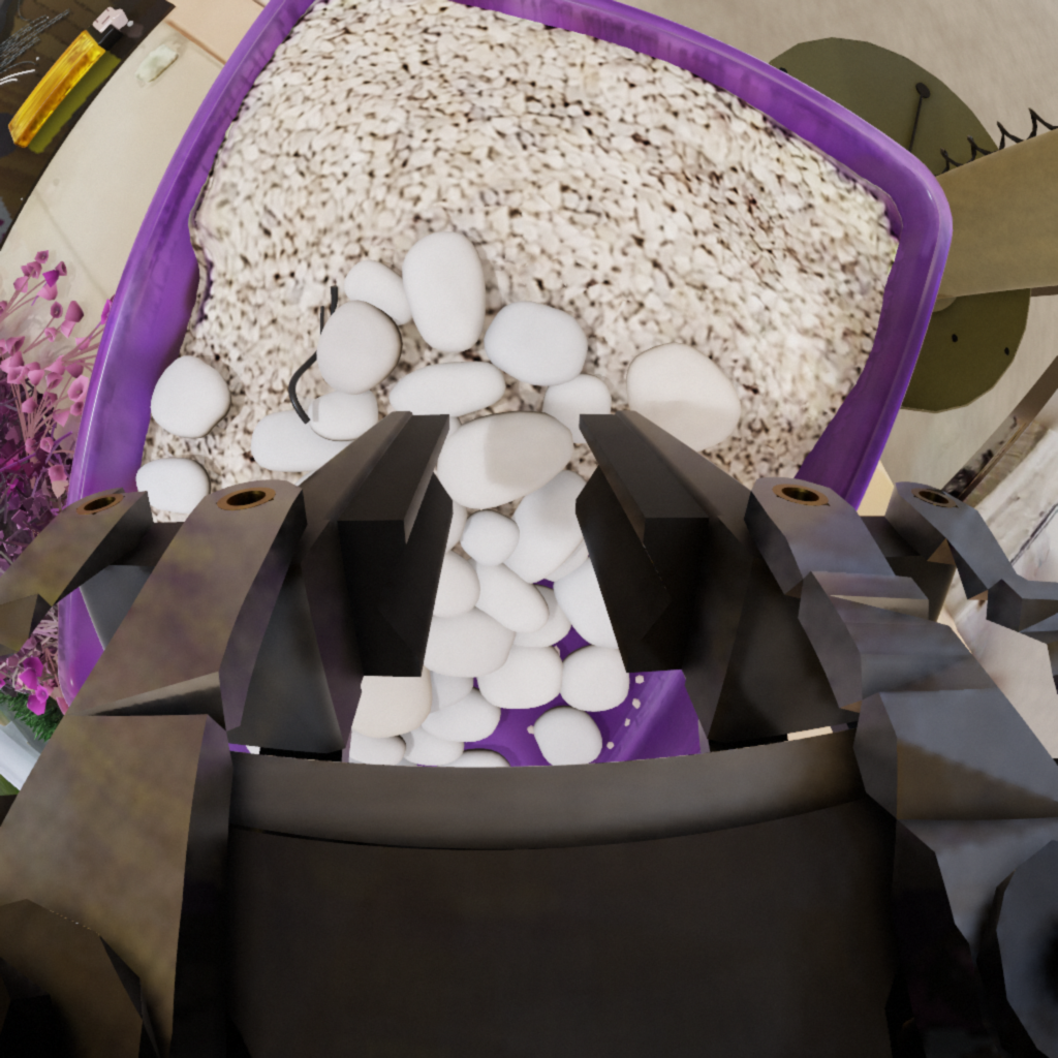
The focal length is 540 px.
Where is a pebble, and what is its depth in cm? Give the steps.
Position in the image: (528, 350)
Edge pixels: (488, 328), (584, 360)
Apparent span = sqrt((584 - 488)^2 + (360 - 328)^2) = 101 px
Actual span: about 2.7 cm
Distance = focal length * actual span / apparent span = 540 * 2.7 / 101 = 14.4 cm
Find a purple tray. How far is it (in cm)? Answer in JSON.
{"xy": [913, 293], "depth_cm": 12.2}
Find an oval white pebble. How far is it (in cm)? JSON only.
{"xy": [439, 289], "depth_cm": 12.6}
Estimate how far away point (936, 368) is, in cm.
58.6
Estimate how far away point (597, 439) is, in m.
0.088
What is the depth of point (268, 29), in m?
0.102
